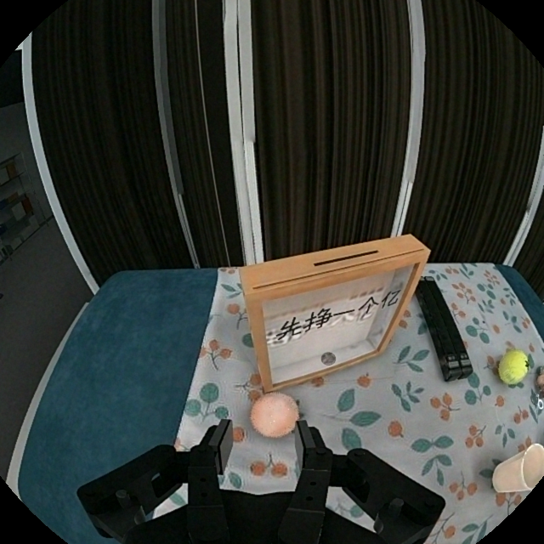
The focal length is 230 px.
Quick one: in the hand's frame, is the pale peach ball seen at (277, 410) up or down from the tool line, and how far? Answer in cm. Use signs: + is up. -4.8
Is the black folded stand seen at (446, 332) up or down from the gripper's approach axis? up
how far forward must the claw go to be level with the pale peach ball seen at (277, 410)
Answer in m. 0.143
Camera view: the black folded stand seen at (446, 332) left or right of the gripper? right
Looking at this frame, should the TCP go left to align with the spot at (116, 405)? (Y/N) Y
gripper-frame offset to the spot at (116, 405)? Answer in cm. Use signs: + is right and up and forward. (-27.0, -10.3, 19.5)
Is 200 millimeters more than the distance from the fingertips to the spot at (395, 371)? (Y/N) N
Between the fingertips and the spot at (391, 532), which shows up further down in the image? the spot at (391, 532)
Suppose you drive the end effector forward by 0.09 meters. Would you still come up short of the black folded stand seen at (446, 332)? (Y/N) Y
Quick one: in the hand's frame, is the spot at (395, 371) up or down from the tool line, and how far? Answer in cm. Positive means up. -3.2
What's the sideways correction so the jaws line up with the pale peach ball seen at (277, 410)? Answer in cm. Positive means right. 1.2
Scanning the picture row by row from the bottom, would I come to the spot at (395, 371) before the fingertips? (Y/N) N
